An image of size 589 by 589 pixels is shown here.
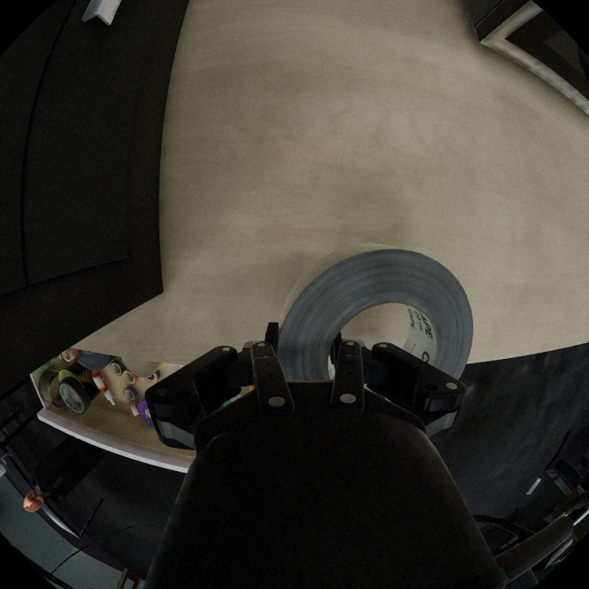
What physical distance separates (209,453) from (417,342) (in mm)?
176

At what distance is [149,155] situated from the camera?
19.2 cm

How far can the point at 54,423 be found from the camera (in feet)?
1.296

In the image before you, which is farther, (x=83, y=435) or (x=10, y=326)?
(x=83, y=435)

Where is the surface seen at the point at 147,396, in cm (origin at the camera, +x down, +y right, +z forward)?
(4.0, -5.8, 8.6)

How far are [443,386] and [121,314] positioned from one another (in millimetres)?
216

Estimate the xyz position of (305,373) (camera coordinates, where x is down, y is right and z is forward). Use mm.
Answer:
(49, 7, 156)

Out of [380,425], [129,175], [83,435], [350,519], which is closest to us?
[350,519]

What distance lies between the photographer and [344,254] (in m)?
0.154

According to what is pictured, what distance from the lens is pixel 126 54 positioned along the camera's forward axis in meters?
0.108

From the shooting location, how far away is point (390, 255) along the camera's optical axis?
0.138 metres

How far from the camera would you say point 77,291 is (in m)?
0.125

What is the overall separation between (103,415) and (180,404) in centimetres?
62.3

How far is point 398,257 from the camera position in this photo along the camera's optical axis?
0.138m

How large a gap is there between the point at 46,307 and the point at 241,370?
0.392ft

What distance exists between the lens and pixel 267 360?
0.114 m
